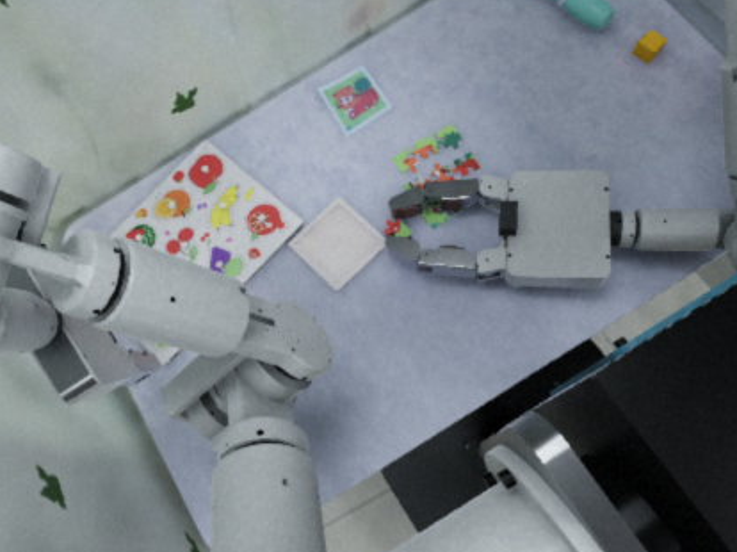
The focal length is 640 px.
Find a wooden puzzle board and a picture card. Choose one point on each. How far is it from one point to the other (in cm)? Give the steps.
Wooden puzzle board: pixel (342, 255), depth ≈ 95.0 cm
Picture card: pixel (346, 97), depth ≈ 102.1 cm
Difference across the image ≈ 25.8 cm
Depth difference = 102.1 − 95.0 = 7.1 cm
Total distance = √(difference across the image² + depth difference²) = √(25.8² + 7.1²) = 26.8 cm
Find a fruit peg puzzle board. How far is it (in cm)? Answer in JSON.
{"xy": [250, 191], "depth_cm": 99.5}
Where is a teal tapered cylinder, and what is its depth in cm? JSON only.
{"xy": [595, 16], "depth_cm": 95.6}
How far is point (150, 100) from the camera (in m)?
0.929
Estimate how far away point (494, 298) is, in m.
0.902
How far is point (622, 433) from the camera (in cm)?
30.4
